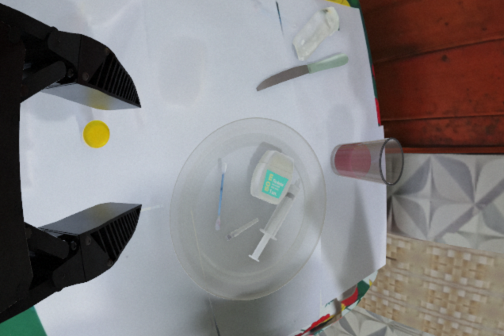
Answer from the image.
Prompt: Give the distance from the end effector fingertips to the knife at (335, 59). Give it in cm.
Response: 38.5

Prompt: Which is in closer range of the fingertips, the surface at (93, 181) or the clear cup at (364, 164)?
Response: surface at (93, 181)

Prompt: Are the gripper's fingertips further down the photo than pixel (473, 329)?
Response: Nope

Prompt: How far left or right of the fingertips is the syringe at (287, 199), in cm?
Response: right: 9.8

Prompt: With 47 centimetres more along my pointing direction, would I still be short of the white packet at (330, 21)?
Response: Nope

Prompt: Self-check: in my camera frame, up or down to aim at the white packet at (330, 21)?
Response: up

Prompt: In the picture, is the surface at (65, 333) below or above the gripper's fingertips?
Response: Below

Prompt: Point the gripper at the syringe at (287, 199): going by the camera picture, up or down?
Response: down

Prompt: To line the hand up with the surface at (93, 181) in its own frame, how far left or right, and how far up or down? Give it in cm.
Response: left: 9.6, down: 2.9

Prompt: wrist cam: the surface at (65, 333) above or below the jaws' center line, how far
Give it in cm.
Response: down: 20.0

